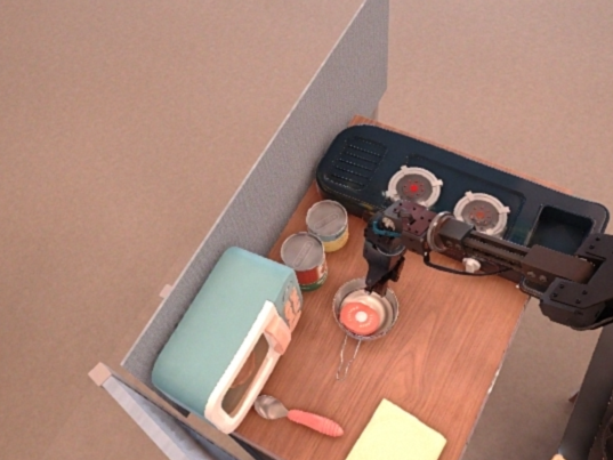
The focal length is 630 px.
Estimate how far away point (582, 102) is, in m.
1.96
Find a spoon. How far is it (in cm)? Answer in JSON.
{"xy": [315, 422], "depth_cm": 88.7}
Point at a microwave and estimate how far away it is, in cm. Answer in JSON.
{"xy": [263, 299], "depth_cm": 83.7}
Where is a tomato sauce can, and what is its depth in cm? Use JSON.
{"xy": [298, 247], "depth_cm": 95.5}
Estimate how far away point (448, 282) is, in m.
0.98
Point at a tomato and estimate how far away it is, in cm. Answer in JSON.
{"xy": [351, 317], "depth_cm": 93.6}
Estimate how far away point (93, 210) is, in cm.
200.4
